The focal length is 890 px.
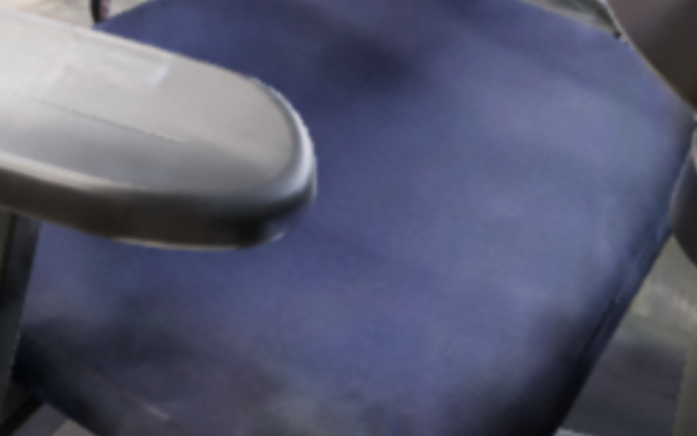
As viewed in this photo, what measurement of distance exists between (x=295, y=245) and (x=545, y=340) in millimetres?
144

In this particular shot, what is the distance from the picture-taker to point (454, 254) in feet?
1.625

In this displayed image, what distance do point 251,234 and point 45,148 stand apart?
2.76 inches

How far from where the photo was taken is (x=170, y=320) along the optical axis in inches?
17.37

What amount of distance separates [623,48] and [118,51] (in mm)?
493

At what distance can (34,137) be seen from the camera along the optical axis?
0.291 metres

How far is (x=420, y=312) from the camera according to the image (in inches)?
18.07

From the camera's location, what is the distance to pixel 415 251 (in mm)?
494

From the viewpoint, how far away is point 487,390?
16.82 inches

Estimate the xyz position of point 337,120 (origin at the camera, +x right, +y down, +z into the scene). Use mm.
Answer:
(-7, -64, 585)

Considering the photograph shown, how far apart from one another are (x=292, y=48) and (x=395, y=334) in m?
0.285

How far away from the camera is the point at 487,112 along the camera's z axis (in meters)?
0.611

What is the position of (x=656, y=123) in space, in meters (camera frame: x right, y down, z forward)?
(0.224, -0.069, 0.629)

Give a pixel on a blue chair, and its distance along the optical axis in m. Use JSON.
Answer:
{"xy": [354, 168], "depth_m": 0.547}

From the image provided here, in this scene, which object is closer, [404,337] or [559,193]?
[404,337]

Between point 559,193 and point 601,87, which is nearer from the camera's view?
point 559,193

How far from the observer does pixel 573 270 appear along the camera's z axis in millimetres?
496

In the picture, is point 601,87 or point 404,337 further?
point 601,87
